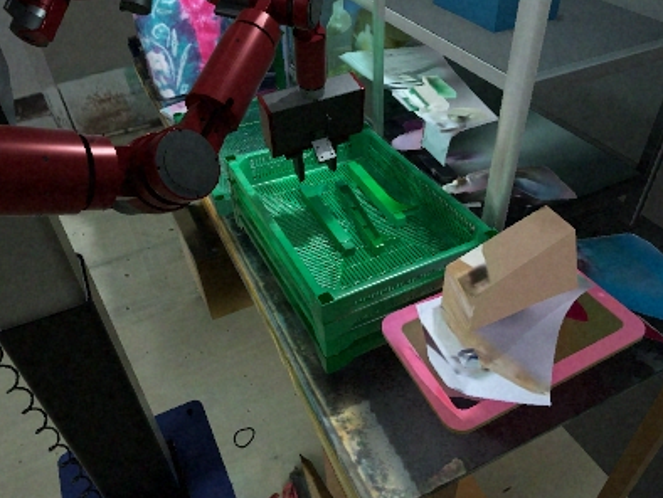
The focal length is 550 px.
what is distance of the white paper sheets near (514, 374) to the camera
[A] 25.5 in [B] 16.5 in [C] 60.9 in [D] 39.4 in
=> A
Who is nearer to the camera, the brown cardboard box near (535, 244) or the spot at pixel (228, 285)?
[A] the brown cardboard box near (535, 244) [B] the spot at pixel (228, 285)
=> A
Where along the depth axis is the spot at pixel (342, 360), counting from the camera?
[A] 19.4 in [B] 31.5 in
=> B
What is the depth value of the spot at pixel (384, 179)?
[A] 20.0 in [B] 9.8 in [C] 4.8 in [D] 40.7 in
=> D
